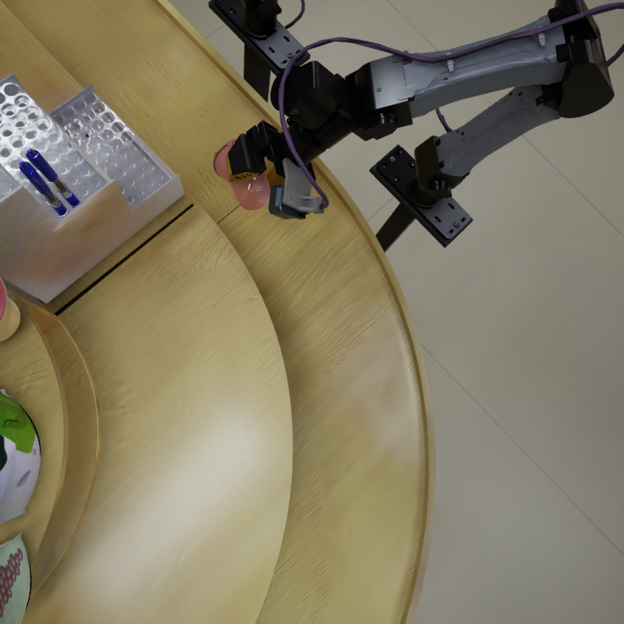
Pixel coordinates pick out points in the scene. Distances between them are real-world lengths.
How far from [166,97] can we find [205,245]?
380 mm

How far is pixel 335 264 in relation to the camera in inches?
36.44

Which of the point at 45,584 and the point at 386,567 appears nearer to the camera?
the point at 45,584

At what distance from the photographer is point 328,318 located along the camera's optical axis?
2.965 ft

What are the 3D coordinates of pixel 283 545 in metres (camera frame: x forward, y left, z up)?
(0.818, 0.045, -0.378)

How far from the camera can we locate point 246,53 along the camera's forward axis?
106.2cm

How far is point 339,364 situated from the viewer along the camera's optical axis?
0.890 meters

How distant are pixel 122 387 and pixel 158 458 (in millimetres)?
108

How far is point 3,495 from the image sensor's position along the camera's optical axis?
1.509 feet

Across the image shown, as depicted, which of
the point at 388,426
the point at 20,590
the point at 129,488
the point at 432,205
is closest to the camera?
the point at 20,590

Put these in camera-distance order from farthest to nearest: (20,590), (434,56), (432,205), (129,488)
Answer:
(432,205)
(129,488)
(434,56)
(20,590)

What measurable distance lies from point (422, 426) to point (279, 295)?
34.2 cm

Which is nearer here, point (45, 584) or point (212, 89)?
point (45, 584)

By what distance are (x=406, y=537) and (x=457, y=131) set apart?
2.185 ft

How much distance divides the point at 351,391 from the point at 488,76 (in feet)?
1.720

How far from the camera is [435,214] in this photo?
963 mm

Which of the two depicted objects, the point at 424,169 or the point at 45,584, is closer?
the point at 45,584

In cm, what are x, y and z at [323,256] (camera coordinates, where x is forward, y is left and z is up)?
(92.6, -2.2, 10.2)

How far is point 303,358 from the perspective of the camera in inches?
34.77

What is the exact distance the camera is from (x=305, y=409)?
86.6 centimetres

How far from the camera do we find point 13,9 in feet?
3.068

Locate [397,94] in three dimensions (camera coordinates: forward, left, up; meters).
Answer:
(0.614, -0.104, 0.264)

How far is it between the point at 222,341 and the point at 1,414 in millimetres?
296
